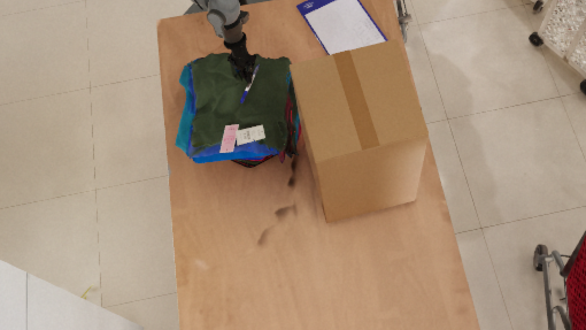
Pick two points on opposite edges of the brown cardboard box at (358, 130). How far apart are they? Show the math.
Actual span ~ 33.2 cm
Opposite edges: (305, 144), (422, 114)
Apparent span = sqrt((422 - 305)**2 + (144 - 114)**2) = 121 px
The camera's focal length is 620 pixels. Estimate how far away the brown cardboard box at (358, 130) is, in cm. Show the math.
Distance = focal length * actual span / apparent span = 620 * 33.2 / 121 = 170.1 cm
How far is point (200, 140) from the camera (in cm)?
207.3
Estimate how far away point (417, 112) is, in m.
1.701
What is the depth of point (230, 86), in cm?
212.5
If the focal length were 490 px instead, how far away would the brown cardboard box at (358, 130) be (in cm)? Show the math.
Distance = focal length * actual span / apparent span = 490 * 33.2 / 121 = 134.4 cm
